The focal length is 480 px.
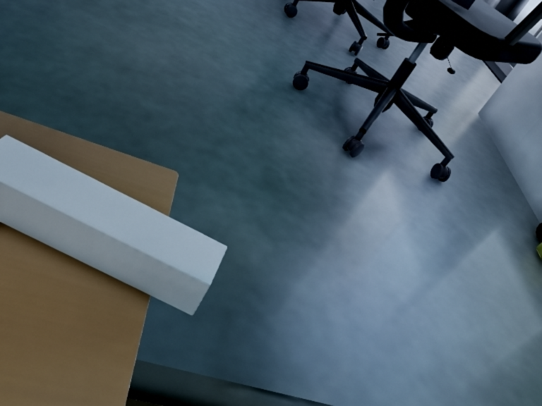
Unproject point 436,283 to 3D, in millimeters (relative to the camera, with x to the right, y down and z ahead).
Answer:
(465, 227, 1356)

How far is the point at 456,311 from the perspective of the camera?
1302 millimetres

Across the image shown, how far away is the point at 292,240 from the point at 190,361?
45.5 centimetres

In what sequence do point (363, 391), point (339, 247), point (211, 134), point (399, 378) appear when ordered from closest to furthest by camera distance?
point (363, 391), point (399, 378), point (339, 247), point (211, 134)

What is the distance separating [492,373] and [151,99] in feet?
3.837

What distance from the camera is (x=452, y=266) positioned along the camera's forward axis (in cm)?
145.7

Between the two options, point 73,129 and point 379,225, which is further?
point 379,225

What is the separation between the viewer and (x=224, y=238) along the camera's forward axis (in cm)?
111.9

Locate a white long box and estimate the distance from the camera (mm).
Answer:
(175,263), 302 mm

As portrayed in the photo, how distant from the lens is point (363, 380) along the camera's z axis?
0.992 meters

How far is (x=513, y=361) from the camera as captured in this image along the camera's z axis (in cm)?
125.3

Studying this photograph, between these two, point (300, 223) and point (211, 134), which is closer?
point (300, 223)

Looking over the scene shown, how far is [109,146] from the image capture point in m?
1.176

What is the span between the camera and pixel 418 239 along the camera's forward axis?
1.486 metres

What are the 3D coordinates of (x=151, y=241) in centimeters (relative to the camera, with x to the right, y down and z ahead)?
(-7.6, 2.4, 30.7)

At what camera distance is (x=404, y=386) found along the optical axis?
1.028 metres

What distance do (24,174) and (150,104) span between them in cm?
113.3

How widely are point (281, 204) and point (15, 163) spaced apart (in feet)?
3.369
